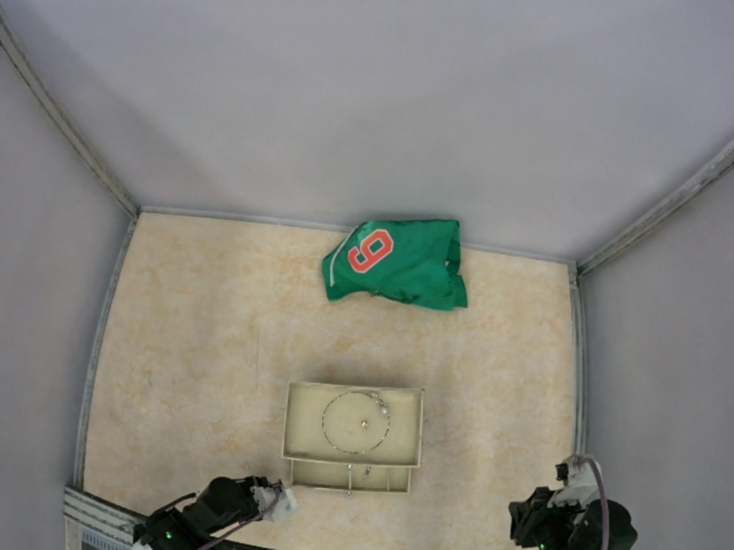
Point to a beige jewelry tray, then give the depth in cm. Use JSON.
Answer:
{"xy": [356, 410], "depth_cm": 59.8}

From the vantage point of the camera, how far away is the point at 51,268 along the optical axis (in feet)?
1.860

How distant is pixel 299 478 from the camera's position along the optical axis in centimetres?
63.7

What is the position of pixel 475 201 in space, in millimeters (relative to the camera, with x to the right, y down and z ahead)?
(213, -146, 695)

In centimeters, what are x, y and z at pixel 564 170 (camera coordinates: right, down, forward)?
(34.4, -18.3, 56.1)

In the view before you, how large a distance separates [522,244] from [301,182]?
53.1 cm

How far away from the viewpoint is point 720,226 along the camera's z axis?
42.5cm

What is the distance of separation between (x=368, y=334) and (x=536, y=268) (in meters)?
0.444

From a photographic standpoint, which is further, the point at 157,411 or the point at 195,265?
the point at 195,265

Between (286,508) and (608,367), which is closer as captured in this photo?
(286,508)

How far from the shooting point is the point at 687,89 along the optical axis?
1.086ft

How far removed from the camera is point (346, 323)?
0.763 meters

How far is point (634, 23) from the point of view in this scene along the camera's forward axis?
28.0 cm

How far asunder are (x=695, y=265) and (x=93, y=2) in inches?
41.36

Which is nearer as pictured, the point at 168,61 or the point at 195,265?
the point at 168,61

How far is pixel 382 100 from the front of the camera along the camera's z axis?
0.486 metres

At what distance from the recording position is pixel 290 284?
2.572ft

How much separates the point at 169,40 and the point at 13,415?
72.9 cm
